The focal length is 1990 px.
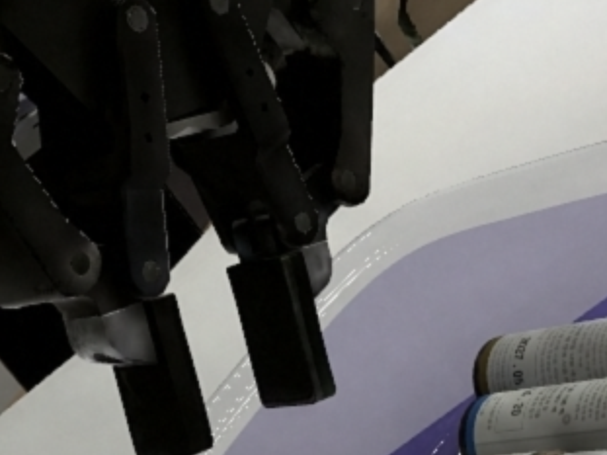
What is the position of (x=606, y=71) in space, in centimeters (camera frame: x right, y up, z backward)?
(10.6, 5.5, -69.8)

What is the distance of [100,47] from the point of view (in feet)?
1.50

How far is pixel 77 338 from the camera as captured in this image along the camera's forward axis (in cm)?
46.2

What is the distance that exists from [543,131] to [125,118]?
0.873 ft

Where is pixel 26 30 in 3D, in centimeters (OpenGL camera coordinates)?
(-6.1, 4.3, -44.7)

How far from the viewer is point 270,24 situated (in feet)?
1.67

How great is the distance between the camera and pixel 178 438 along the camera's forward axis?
0.46m

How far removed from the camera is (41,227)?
1.436 ft

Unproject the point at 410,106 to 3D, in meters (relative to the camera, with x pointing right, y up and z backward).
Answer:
(0.042, 0.048, -0.785)

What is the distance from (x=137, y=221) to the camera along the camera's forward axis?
45.5 centimetres

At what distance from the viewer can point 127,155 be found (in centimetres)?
45.2

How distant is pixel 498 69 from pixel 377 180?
0.07 meters

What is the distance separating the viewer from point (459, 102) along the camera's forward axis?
0.76 m

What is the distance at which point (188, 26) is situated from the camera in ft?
1.56
